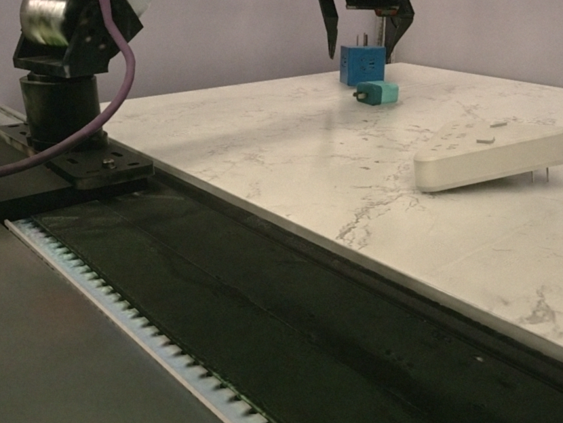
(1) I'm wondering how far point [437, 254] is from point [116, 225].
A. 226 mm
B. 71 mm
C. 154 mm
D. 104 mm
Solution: A. 226 mm
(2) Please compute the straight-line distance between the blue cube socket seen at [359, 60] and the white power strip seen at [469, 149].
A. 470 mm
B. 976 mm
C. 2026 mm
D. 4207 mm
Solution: A. 470 mm
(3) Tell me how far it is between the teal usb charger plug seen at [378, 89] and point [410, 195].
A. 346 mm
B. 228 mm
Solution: A. 346 mm
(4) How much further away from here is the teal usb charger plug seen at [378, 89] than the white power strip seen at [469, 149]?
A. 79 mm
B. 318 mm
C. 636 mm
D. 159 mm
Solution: B. 318 mm
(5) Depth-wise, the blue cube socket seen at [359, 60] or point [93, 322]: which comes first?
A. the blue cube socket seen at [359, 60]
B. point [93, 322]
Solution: B. point [93, 322]
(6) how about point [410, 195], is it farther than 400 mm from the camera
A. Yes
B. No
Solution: A. Yes
